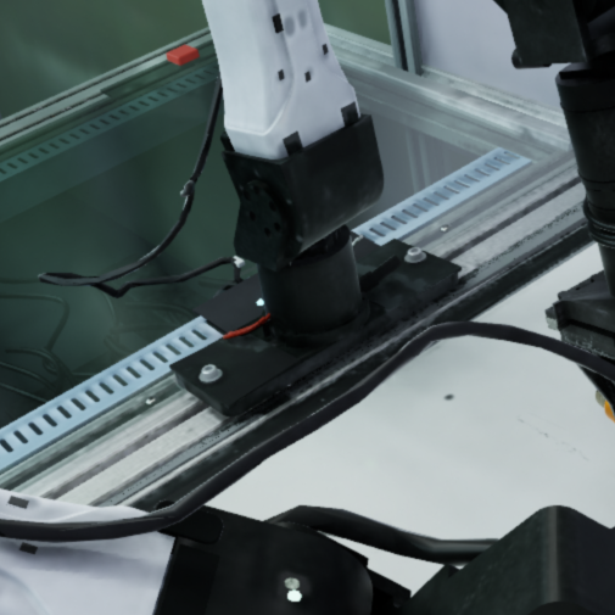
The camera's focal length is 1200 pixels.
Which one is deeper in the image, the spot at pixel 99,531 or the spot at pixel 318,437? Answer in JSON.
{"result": "spot at pixel 318,437"}
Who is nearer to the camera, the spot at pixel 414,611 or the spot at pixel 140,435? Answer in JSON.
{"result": "spot at pixel 414,611"}
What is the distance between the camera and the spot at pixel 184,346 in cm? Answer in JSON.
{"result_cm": 82.4}
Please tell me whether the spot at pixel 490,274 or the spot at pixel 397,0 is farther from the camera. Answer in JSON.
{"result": "spot at pixel 397,0"}
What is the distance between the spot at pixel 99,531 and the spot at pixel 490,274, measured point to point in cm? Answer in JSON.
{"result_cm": 54.4}
